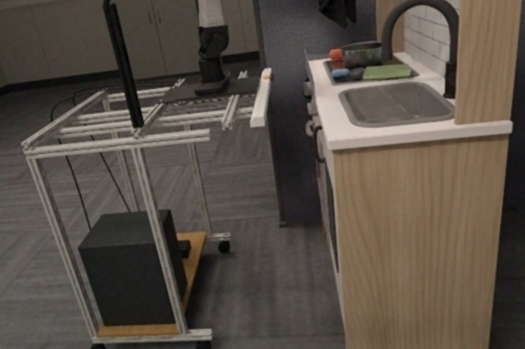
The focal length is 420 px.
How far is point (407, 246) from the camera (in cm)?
77.3
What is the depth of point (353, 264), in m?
0.799
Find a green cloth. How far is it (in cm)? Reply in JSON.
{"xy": [394, 73], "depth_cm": 97.1}
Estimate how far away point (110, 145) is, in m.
0.914
